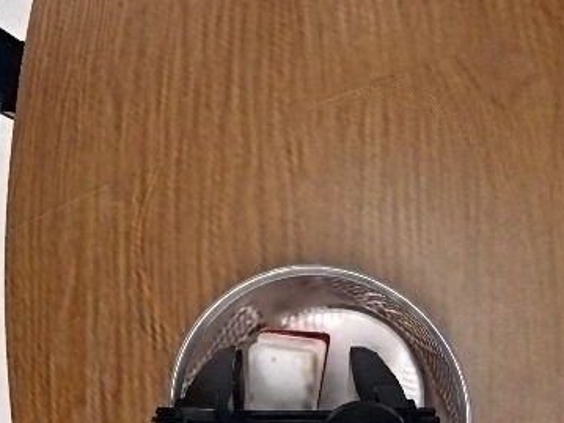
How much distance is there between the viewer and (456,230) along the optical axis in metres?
0.223

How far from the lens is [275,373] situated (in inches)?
8.18

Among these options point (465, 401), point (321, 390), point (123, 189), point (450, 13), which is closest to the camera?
point (465, 401)

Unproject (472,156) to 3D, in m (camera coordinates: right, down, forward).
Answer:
(0.088, -0.027, 0.228)

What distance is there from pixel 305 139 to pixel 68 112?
147 millimetres

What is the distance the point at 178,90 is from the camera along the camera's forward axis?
0.272m

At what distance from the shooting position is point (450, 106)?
0.235 meters

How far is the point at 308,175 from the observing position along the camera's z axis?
24.5 cm

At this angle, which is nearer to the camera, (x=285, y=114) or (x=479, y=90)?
(x=479, y=90)

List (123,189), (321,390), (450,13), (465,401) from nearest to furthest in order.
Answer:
1. (465,401)
2. (321,390)
3. (450,13)
4. (123,189)

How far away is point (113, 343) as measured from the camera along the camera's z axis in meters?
0.254

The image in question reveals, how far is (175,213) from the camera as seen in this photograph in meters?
0.258

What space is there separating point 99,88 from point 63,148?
4.1cm

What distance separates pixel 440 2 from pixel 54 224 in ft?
0.798

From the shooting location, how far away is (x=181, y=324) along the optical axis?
24.6 cm

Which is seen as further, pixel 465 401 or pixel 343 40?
pixel 343 40

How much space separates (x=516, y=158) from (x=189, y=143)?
16.2cm

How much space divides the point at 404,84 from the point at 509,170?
0.065m

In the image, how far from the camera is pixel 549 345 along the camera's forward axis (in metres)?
0.203

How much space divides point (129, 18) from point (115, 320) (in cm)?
17.8

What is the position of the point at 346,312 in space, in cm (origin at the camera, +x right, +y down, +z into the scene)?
(2.9, 4.5, 22.6)

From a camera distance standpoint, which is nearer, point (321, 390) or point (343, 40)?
point (321, 390)

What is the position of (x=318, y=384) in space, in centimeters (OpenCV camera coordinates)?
(1.5, 7.4, 21.2)
